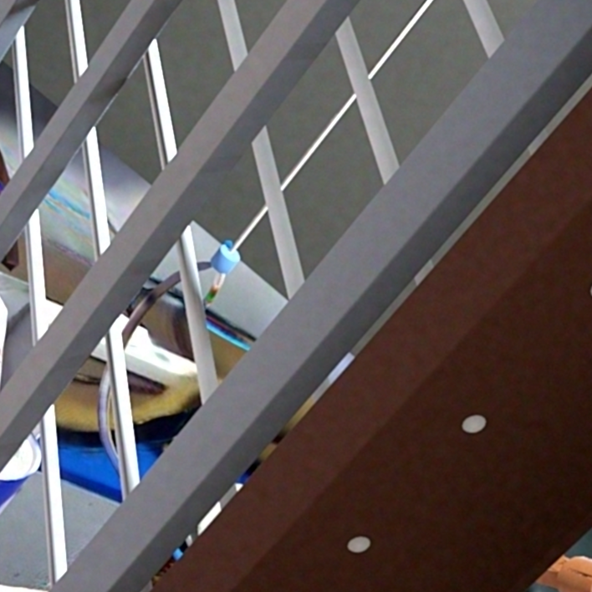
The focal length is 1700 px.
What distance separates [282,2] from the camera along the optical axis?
3.602 meters

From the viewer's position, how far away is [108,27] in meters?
3.573

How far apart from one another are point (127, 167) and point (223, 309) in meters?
0.298

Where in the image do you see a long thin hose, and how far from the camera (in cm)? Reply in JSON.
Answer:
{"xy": [168, 283], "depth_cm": 195.6}

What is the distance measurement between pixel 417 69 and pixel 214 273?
1.134m

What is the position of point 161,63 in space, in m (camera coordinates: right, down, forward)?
(-0.288, -0.499, 3.653)

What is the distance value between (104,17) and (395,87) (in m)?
0.675

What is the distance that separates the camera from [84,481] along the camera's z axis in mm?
2428

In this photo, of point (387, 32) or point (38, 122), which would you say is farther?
point (387, 32)

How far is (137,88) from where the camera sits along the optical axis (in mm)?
3686

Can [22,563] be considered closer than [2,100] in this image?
Yes

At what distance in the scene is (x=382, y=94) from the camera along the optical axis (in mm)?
3801

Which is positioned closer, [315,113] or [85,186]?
[85,186]

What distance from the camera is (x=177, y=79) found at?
3688 mm

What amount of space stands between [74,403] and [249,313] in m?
0.489

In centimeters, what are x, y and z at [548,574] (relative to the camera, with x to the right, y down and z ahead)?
(32.8, 36.2, 220.6)

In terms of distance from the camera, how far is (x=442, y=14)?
3.686 m

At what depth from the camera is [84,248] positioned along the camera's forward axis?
2.741 m
